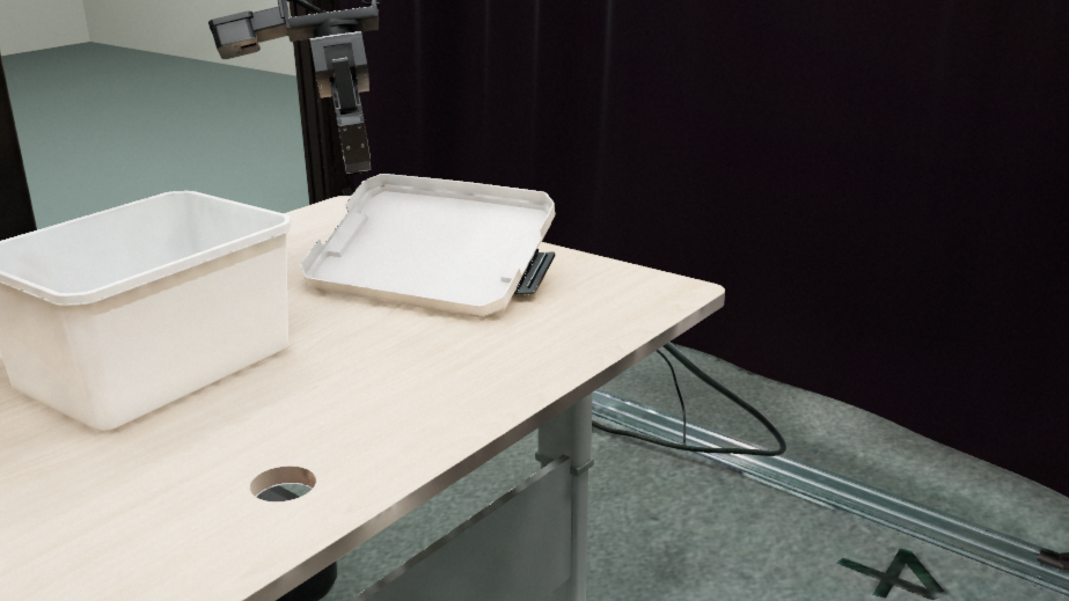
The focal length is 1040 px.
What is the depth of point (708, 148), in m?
2.241
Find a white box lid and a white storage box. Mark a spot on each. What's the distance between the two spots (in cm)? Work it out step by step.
White box lid: at (446, 240), depth ~ 114.3 cm
White storage box: at (165, 308), depth ~ 85.3 cm
Offset across the image ~ 23.8 cm
Depth offset = 114.3 - 85.3 = 29.0 cm
Straight-line distance = sqrt(offset across the image**2 + depth offset**2) = sqrt(23.8**2 + 29.0**2) = 37.5 cm
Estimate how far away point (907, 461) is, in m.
1.933
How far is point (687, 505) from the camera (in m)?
1.825
